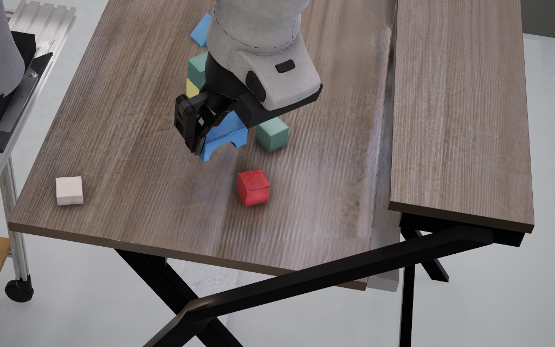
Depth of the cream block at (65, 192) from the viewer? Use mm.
~1079 mm
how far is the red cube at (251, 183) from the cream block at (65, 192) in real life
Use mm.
~210 mm
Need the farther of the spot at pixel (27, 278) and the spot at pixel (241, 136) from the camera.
The spot at pixel (27, 278)
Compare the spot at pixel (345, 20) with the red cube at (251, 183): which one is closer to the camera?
The red cube at (251, 183)
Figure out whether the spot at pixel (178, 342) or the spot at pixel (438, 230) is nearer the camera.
The spot at pixel (438, 230)
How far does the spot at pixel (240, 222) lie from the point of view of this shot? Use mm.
~1092 mm
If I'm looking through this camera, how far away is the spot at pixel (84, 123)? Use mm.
~1181 mm
